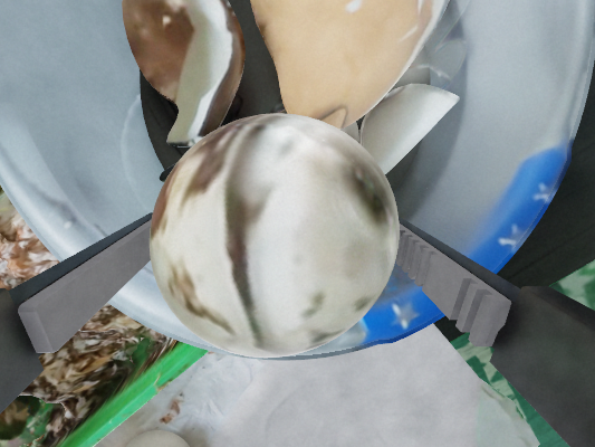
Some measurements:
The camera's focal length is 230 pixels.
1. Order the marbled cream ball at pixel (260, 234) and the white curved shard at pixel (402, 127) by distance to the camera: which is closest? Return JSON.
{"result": "marbled cream ball"}
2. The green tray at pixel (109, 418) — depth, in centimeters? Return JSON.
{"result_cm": 24.0}
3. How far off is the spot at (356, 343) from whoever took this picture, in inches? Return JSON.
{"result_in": 6.0}
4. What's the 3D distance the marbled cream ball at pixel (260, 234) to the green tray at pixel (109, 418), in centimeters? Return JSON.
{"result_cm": 33.9}
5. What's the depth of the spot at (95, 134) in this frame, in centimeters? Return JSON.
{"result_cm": 17.3}
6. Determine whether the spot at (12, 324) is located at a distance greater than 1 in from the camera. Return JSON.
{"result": true}
